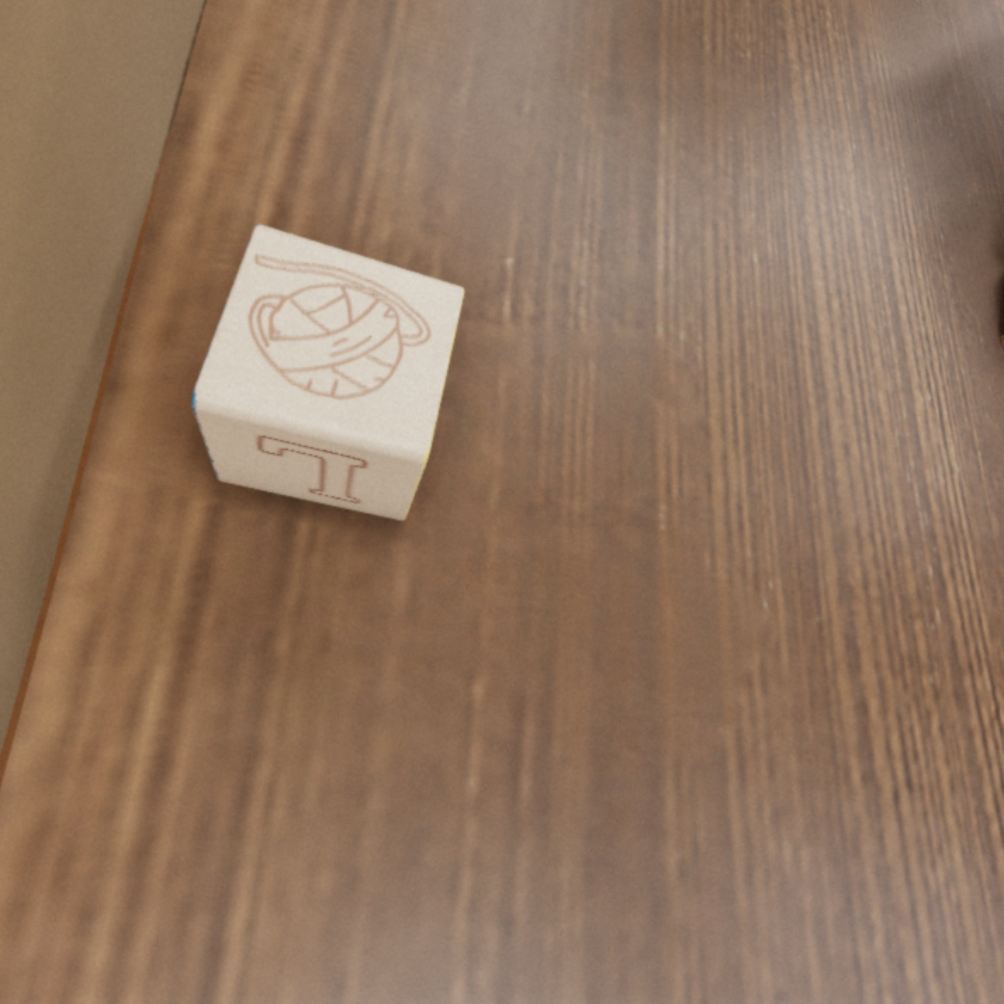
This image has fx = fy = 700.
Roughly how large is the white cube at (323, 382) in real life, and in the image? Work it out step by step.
True span: about 3.9 cm
Edges: (288, 496), (363, 256)
Span in the image = sqrt((363 - 288)^2 + (496 - 256)^2) = 251 px
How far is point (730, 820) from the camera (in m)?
0.123
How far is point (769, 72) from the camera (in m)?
0.198
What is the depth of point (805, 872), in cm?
12.4
